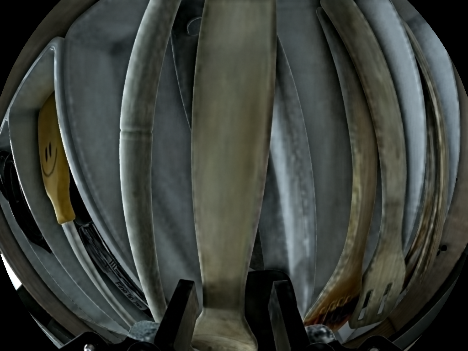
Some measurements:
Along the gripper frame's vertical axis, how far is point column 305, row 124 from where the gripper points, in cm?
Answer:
Up by 8.6 centimeters.
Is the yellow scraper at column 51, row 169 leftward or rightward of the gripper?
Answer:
Left.
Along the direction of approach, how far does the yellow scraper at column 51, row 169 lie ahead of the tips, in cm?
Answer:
Approx. 0.9 centimeters.
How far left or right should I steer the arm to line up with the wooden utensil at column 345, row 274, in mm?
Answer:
Right by 76 millimeters.
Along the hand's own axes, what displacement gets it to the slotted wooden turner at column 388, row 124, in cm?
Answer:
Right by 9.0 centimeters, then up by 8.9 centimeters, then forward by 0.8 centimeters.
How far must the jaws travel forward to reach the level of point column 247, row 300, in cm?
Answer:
Approx. 4.2 centimeters.
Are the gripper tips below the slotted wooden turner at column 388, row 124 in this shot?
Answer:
Yes.
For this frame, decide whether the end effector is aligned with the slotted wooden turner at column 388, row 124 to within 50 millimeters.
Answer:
No.
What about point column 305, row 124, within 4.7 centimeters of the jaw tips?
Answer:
No.
